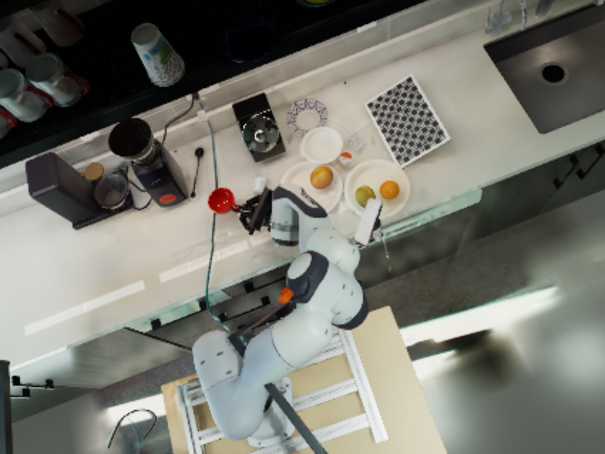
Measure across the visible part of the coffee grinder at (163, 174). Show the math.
Physical size ≈ 15.1 cm
Opposite edges: (145, 190), (177, 163)
Apparent size = √((177 − 145)² + (190 − 163)²) = 42 px
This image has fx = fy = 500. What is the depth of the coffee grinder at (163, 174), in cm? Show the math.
Depth = focal length × physical size / apparent size = 500 × 15.1 / 42 = 179.8 cm
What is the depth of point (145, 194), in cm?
183.5
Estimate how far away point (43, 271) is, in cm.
178.1
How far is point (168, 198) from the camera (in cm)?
173.9
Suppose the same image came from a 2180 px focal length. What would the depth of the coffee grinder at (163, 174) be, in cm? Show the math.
Depth = focal length × physical size / apparent size = 2180 × 15.1 / 42 = 783.8 cm
